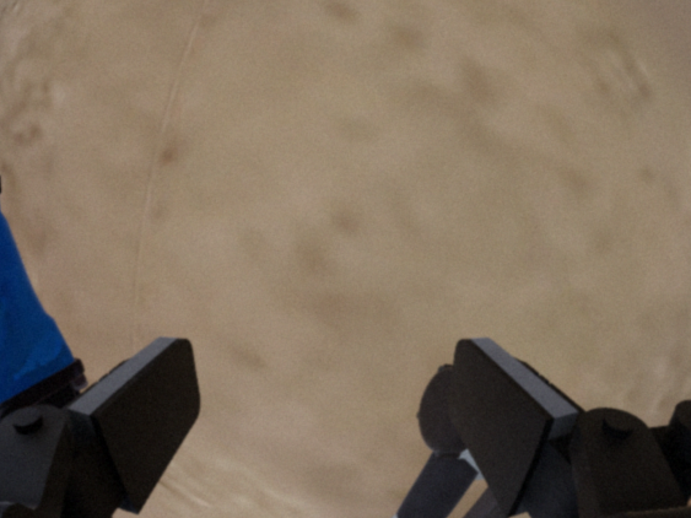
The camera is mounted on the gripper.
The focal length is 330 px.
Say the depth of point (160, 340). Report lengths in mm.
64mm
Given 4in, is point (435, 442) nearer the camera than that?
no
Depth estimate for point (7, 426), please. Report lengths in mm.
23mm
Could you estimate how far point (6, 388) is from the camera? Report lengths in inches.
3.8in
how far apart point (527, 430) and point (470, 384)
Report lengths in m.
0.023m
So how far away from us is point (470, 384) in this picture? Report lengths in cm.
6.4cm
